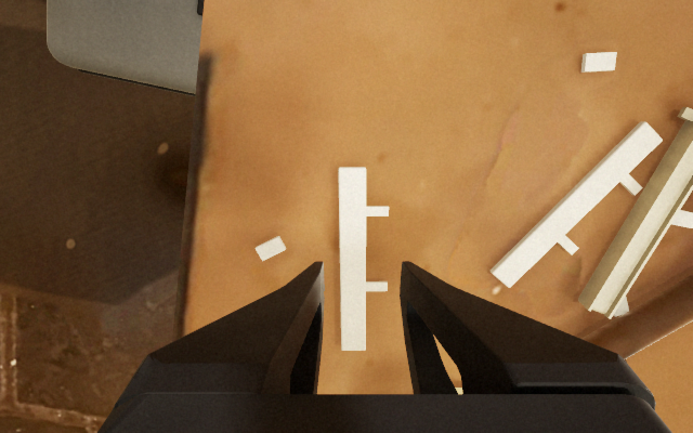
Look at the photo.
<question>Is the white strip at pixel <538, 236> leftwards compared to the claw?</question>
<answer>nope</answer>
<question>In which direction and by how much should the end effector translate sideways to align with the white offcut at pixel <264, 252>?</question>
<answer>Estimate: 0.041 metres to the left.</answer>
<question>how much distance between gripper fingers and the white plastic strip at pixel <356, 179></question>
<answer>Looks like 0.045 metres.</answer>
<question>Fingers closer to the point at <351, 233> or the point at <682, 319>?</question>
<answer>The point at <351, 233> is the closer one.</answer>
<question>How far must the arm move sideways so the gripper is aligned with the point at <630, 238>?</question>
<answer>That's 0.113 metres to the right.</answer>
<question>Along the approach direction, how far is the point at <630, 238> past the fingertips?</question>
<answer>Approximately 0.030 metres.</answer>
